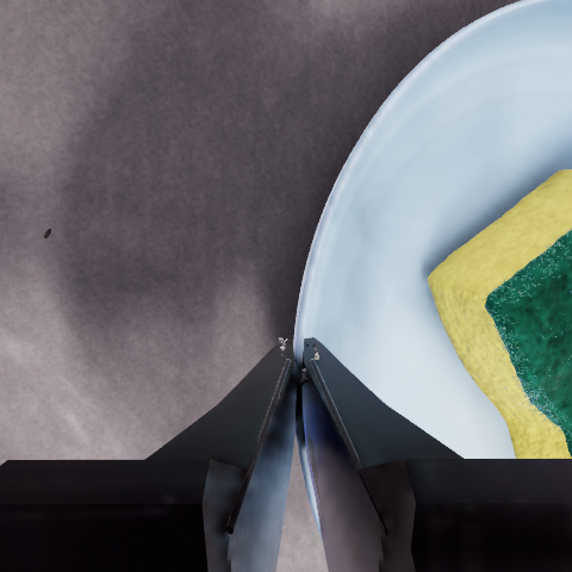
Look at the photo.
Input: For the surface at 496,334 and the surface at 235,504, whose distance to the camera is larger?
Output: The surface at 496,334.
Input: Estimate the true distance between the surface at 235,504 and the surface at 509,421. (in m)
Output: 0.124 m.
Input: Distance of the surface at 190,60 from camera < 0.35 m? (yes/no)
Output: Yes.
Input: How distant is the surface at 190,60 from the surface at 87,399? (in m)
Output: 0.100 m.
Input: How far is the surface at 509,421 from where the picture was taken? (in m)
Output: 0.170 m.
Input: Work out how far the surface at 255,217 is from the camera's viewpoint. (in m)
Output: 0.172 m.
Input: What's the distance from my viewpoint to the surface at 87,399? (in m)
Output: 0.159 m.
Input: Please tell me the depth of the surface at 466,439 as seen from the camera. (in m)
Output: 0.167 m.
